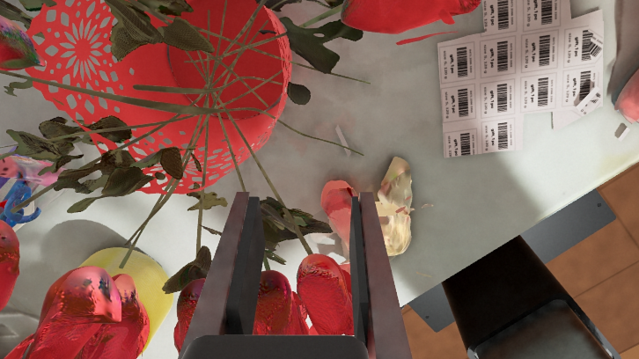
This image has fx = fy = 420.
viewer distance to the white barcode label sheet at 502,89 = 40.5 centimeters.
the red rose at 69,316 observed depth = 20.5 centimeters.
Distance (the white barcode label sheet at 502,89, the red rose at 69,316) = 39.4 centimeters.
